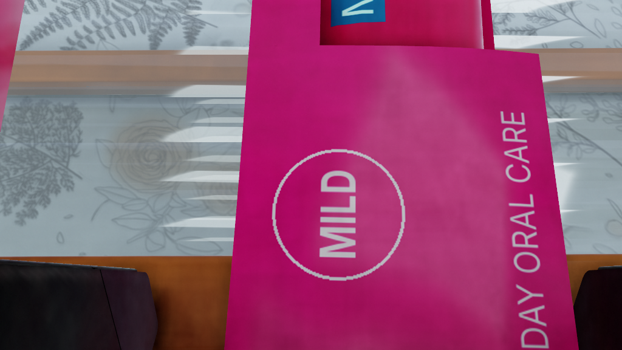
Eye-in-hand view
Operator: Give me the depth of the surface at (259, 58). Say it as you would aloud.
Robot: Seventy-one millimetres
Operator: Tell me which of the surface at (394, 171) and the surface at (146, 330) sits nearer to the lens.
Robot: The surface at (394, 171)
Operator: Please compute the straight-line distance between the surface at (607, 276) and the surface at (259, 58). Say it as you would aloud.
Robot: Fifty-four millimetres
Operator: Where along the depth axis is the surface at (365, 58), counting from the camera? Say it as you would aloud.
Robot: Seventy millimetres
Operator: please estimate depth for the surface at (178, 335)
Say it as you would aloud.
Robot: Ninety-three millimetres
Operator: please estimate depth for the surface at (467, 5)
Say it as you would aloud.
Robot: Eighty-five millimetres
